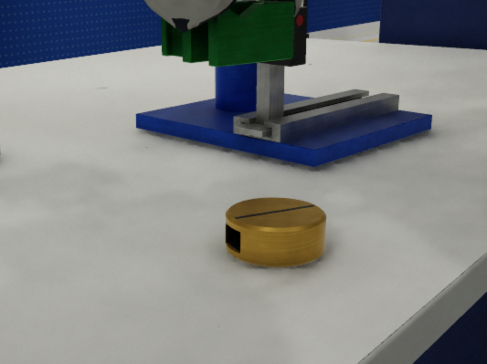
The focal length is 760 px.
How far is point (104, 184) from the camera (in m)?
0.401
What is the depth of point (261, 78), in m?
0.443
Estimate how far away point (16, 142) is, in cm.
49.4
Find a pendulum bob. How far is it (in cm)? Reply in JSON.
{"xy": [288, 224], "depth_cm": 29.0}
